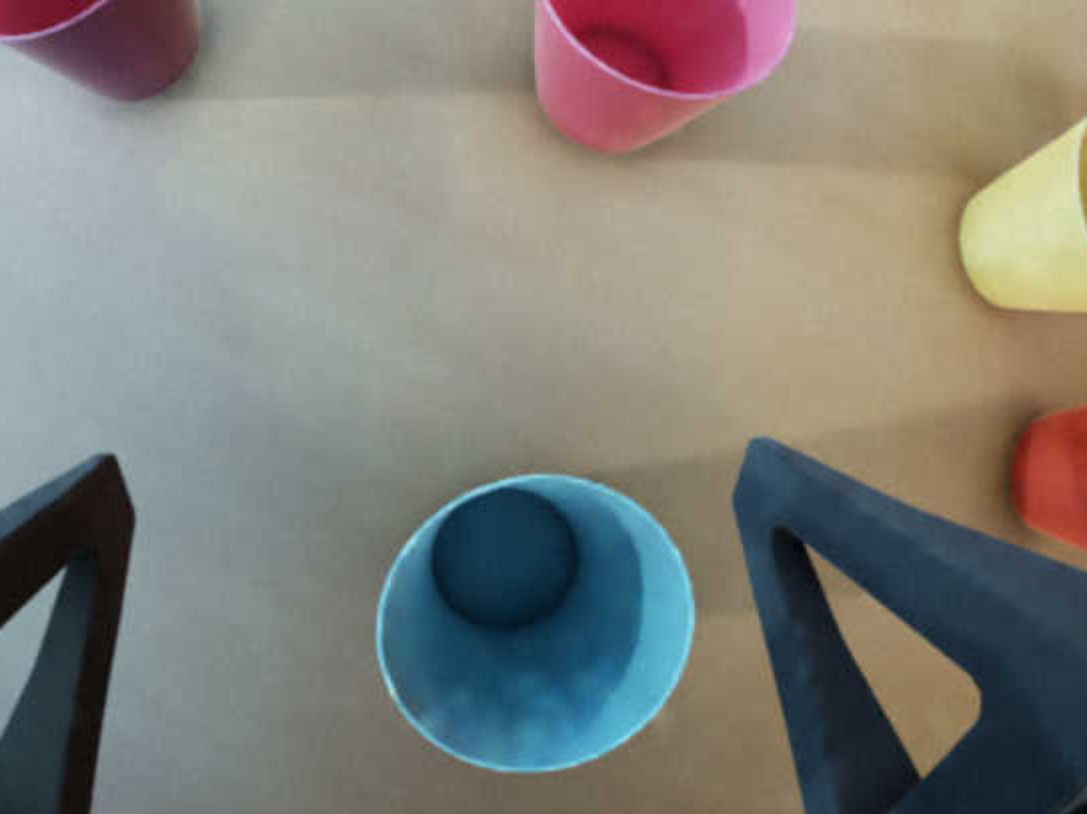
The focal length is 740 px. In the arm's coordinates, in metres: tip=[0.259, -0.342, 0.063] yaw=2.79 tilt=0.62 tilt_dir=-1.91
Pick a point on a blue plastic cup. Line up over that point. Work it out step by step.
Blue plastic cup: pixel (517, 647)
Where the gripper would land: (431, 435)
Error right in the picture ≈ 0.027 m
Error up in the picture ≈ -0.070 m
Picture right, in the arm's axes = (cos(yaw), sin(yaw)) = (cos(2.79), sin(2.79)) = (-0.939, 0.344)
Picture up, in the arm's axes = (-sin(yaw), cos(yaw)) = (-0.344, -0.939)
Move = error right × picture right + error up × picture up = 0.027 × (-0.939, 0.344) + (-0.070) × (-0.344, -0.939) = (-0.001, 0.075) m
Target = tip + move = (0.259, -0.342) + (-0.001, 0.075) = (0.258, -0.267) m
Distance to move = √((-0.001)² + 0.075²) = 0.075 m
Lined up before moving (within 0.02 m)? 0.075 ≥ 0.02, so no
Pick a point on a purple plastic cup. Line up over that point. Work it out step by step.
Purple plastic cup: pixel (127, 11)
Where the gripper would land: (431, 435)
Error right in the picture ≈ -0.087 m
Error up in the picture ≈ 0.124 m
Picture right, in the arm's axes = (cos(yaw), sin(yaw)) = (cos(2.79), sin(2.79)) = (-0.939, 0.344)
Picture up, in the arm's axes = (-sin(yaw), cos(yaw)) = (-0.344, -0.939)
Move = error right × picture right + error up × picture up = -0.087 × (-0.939, 0.344) + 0.124 × (-0.344, -0.939) = (0.039, -0.146) m
Target = tip + move = (0.259, -0.342) + (0.039, -0.146) = (0.298, -0.488) m
Distance to move = √(0.039² + (-0.146)²) = 0.151 m
Lined up before moving (within 0.02 m)? 0.151 ≥ 0.02, so no
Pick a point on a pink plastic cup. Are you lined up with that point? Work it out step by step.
Pink plastic cup: pixel (657, 19)
Where the gripper would land: (431, 435)
Error right in the picture ≈ 0.085 m
Error up in the picture ≈ 0.146 m
Picture right, in the arm's axes = (cos(yaw), sin(yaw)) = (cos(2.79), sin(2.79)) = (-0.939, 0.344)
Picture up, in the arm's axes = (-sin(yaw), cos(yaw)) = (-0.344, -0.939)
Move = error right × picture right + error up × picture up = 0.085 × (-0.939, 0.344) + 0.146 × (-0.344, -0.939) = (-0.130, -0.108) m
Target = tip + move = (0.259, -0.342) + (-0.130, -0.108) = (0.129, -0.450) m
Distance to move = √((-0.130)² + (-0.108)²) = 0.169 m
Lined up (within 0.02 m)? 0.169 ≥ 0.02, so no
